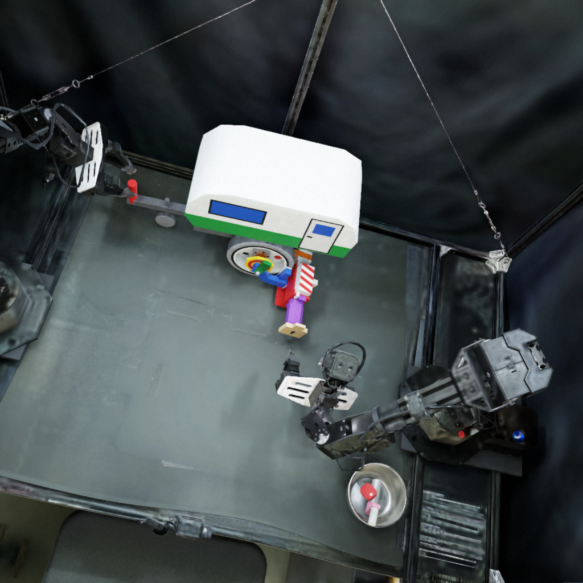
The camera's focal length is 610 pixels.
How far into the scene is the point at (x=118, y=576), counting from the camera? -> 119.0 cm
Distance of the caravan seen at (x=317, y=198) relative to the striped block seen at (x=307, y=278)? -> 21.2 cm
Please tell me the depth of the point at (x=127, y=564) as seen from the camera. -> 120.3 cm
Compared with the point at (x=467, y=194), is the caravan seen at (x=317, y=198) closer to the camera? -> yes
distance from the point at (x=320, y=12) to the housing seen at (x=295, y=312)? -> 57.3 cm
